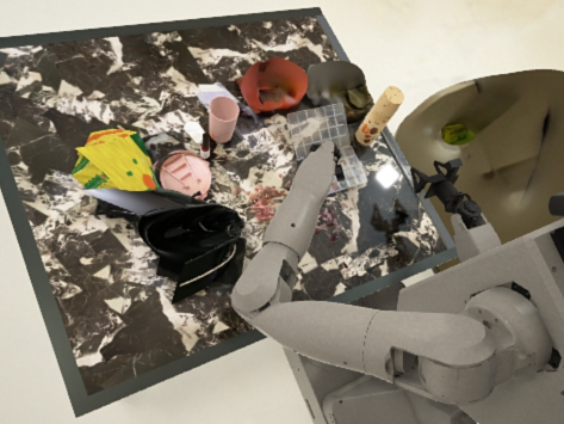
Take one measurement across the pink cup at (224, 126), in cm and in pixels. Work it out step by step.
Actual size ≈ 12.7 cm
Opposite edges: (224, 97), (224, 142)
Size in the image = 142 - 97 = 45 px
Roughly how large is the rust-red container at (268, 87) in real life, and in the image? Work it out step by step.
Actual size ≈ 16.5 cm
Opposite edges: (261, 60), (287, 108)
Size in the image = sqrt((287 - 261)^2 + (108 - 60)^2) = 55 px
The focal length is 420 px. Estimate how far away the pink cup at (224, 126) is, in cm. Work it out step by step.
Depth = focal length * actual size / size in the image = 420 * 12.7 / 45 = 118.5 cm
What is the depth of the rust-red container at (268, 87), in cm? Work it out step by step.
Depth = focal length * actual size / size in the image = 420 * 16.5 / 55 = 126.0 cm
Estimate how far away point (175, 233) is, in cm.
113.8
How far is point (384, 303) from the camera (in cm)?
157.7
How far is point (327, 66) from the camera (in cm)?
139.5
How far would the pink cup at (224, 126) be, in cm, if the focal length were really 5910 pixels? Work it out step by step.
Depth = focal length * actual size / size in the image = 5910 * 12.7 / 45 = 1667.9 cm
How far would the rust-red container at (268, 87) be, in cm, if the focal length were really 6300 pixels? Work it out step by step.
Depth = focal length * actual size / size in the image = 6300 * 16.5 / 55 = 1890.0 cm
